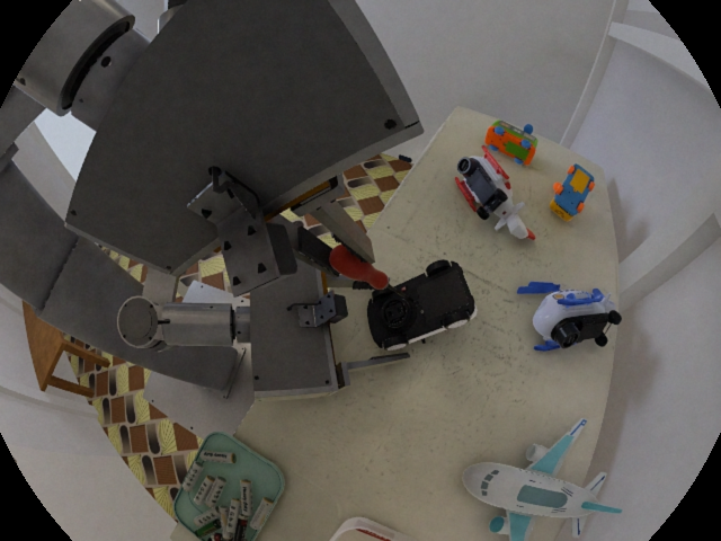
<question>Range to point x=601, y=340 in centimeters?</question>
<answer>Maybe 28.8 centimetres.</answer>
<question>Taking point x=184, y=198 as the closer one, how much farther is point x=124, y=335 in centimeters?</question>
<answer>Around 11.5 centimetres deeper.</answer>
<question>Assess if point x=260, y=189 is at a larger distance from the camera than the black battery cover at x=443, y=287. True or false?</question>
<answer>False.</answer>
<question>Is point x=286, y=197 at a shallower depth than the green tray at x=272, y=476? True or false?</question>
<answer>True.</answer>
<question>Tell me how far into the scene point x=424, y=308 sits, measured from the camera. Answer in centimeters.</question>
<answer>Estimated at 31.0 centimetres.</answer>
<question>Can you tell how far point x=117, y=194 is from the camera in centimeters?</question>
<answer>Its depth is about 8.0 centimetres.</answer>
